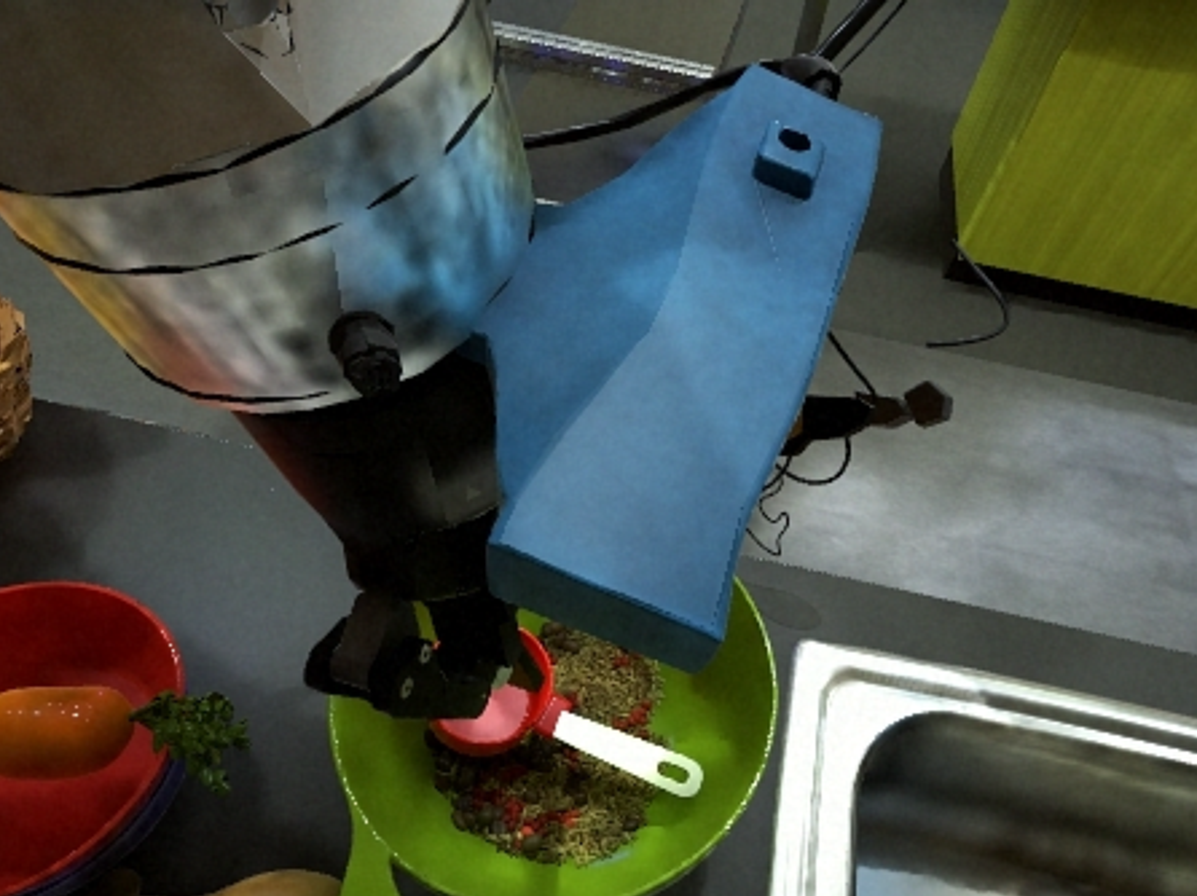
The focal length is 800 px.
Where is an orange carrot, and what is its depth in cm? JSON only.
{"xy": [73, 747], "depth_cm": 31.3}
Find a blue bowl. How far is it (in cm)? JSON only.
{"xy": [95, 865], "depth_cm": 33.0}
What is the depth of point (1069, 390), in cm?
188.3
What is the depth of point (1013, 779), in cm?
47.5
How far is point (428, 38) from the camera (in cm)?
11.3
